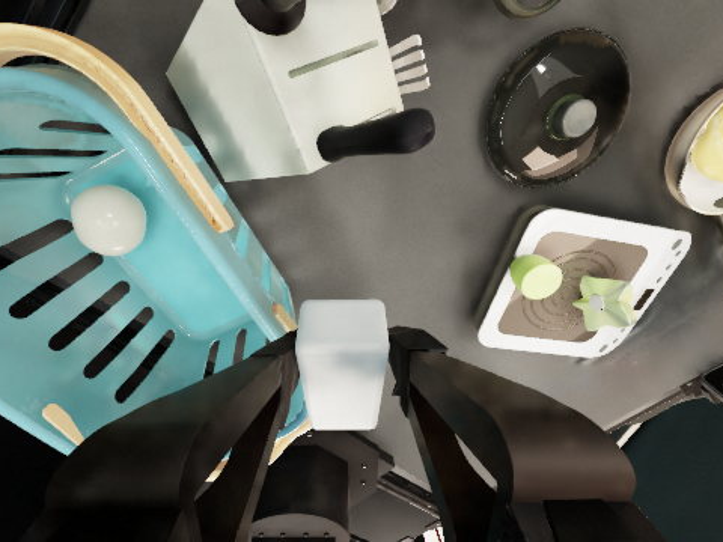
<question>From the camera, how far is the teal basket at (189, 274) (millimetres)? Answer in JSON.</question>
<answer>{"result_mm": 301}</answer>
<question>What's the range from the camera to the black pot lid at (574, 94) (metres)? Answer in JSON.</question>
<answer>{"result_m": 0.251}</answer>
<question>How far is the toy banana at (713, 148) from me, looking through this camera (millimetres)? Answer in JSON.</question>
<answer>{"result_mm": 280}</answer>
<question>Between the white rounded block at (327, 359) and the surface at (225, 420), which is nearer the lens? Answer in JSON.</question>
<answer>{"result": "surface at (225, 420)"}</answer>
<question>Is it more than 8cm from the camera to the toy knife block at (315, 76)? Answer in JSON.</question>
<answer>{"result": true}</answer>
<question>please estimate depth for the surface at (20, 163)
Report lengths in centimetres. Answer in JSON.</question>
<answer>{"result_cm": 18.5}</answer>
